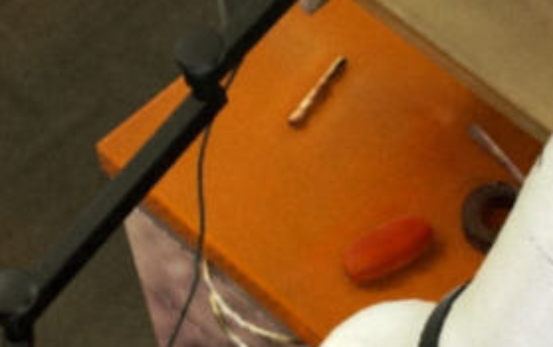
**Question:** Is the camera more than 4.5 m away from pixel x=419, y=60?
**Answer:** Nope.

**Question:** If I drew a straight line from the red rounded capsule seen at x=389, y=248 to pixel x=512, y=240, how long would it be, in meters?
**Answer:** 1.02

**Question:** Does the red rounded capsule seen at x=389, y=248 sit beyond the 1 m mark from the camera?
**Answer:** Yep.

